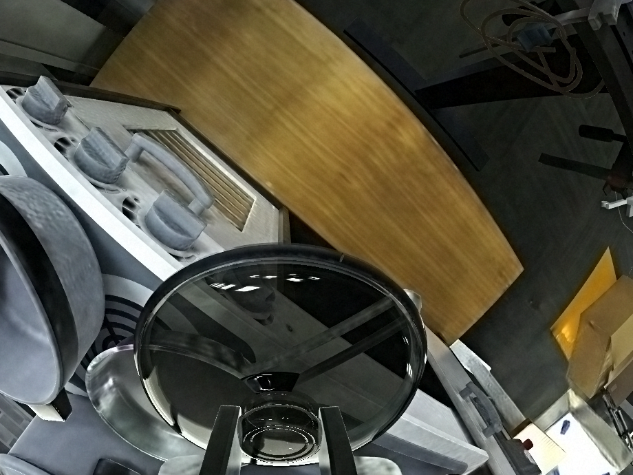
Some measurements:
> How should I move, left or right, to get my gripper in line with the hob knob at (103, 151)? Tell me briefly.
That's left.
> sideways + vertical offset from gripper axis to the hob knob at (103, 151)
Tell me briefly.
Shift 0.121 m to the left and 0.120 m up.
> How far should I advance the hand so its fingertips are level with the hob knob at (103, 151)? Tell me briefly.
Approx. 0.094 m.
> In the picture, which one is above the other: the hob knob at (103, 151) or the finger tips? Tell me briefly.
In the picture, the hob knob at (103, 151) is above the finger tips.
